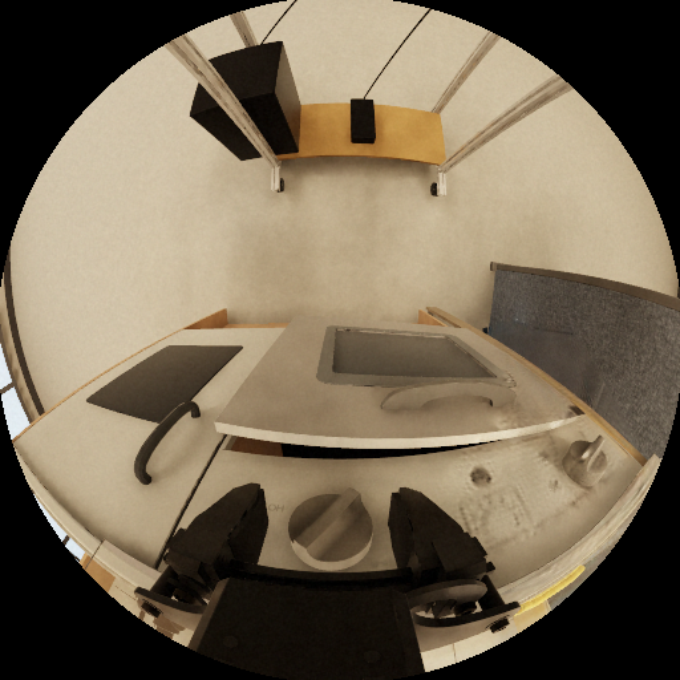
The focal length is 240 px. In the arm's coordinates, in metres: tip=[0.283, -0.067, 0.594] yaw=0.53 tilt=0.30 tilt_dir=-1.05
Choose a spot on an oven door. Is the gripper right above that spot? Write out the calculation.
Oven door: pixel (310, 357)
Spot straight below the gripper: (339, 295)
Error right in the picture ~ -0.027 m
Error up in the picture ~ -0.003 m
Picture right, in the arm's axes = (cos(yaw), sin(yaw)) = (cos(0.53), sin(0.53)) = (0.863, 0.506)
Picture up, in the arm's axes = (-sin(yaw), cos(yaw)) = (-0.506, 0.863)
Move = error right * picture right + error up * picture up = -0.027 * (0.863, 0.506) + (-0.003) * (-0.506, 0.863) = (-0.022, -0.016) m
Goal = tip + move = (0.283, -0.067) + (-0.022, -0.016) = (0.261, -0.083) m
Distance to move = sqrt((-0.022)**2 + (-0.016)**2) = 0.027 m
Lined up (within 0.02 m)? 0.027 >= 0.02, so no
